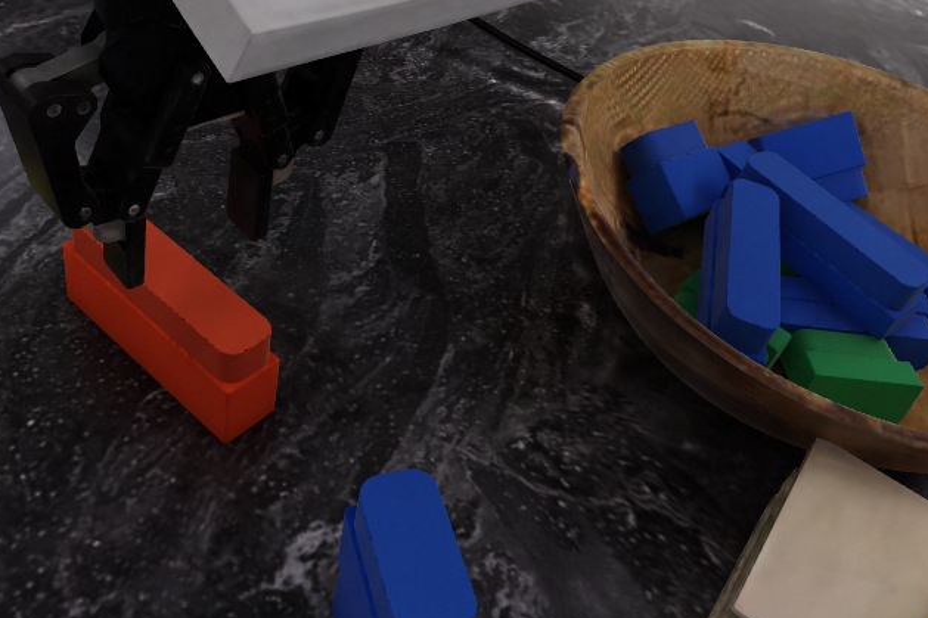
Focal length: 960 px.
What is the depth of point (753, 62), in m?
0.670
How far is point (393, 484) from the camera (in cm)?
34.0
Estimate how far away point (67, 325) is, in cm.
49.1
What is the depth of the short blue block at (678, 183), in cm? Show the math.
Physical size ~ 6.1 cm
Edges: (655, 130), (694, 217)
Apparent size = sqrt((694 - 655)**2 + (217 - 130)**2) = 95 px
Distance from the camera = focal length * physical size / apparent size = 960 * 6.1 / 95 = 61.6 cm
